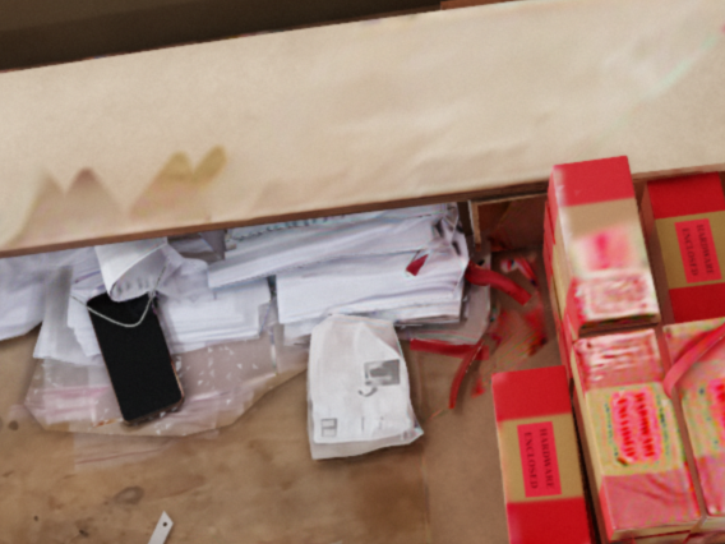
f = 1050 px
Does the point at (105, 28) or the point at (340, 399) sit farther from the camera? The point at (105, 28).
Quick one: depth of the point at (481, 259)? Roughly 1.29 m.
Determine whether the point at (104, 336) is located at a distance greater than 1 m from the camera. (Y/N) Y.
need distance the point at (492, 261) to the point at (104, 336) Roughly 0.49 m.
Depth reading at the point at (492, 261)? Roughly 1.30 m.
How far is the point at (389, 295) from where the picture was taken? Roughly 1.26 m.
